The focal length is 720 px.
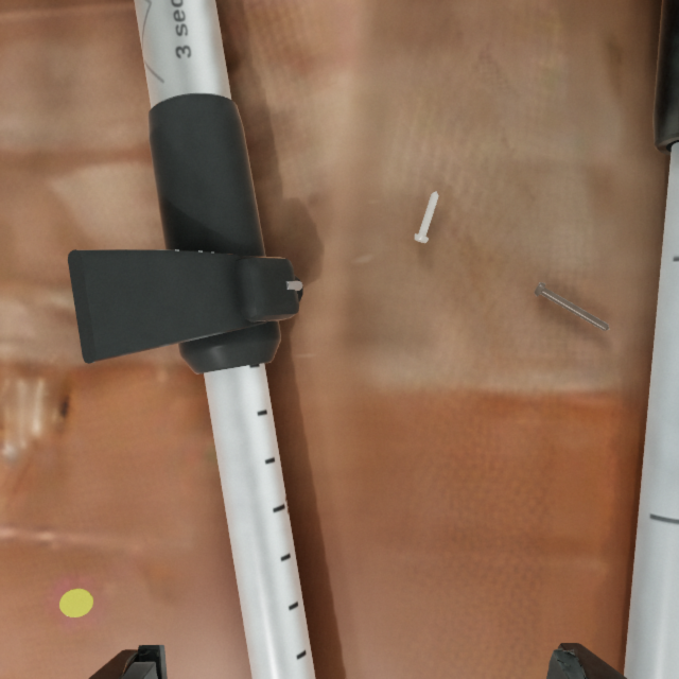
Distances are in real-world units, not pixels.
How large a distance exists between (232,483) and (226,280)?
4.5 centimetres

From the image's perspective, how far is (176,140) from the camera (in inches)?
6.17

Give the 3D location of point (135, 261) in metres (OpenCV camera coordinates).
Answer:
(-0.040, -0.015, 0.141)

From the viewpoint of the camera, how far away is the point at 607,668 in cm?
8.1

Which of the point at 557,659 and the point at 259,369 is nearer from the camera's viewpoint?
the point at 557,659

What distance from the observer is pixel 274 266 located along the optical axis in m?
0.156

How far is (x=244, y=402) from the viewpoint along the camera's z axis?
0.159 meters

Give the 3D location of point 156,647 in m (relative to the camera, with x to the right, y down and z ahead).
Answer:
(-0.022, 0.037, 0.087)

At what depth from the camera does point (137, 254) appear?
0.141 meters

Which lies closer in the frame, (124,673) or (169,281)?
(124,673)

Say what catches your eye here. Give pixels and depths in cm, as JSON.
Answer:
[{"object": "small screw", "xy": [591, 318], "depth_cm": 16.7}, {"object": "silver trekking pole", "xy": [209, 232], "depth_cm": 15.5}]

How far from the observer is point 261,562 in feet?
0.516

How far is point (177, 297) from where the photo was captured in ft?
0.472

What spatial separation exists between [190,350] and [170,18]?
0.073 meters

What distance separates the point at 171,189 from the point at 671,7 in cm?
11.3

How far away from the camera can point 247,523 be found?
158 mm

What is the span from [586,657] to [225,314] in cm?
9.4
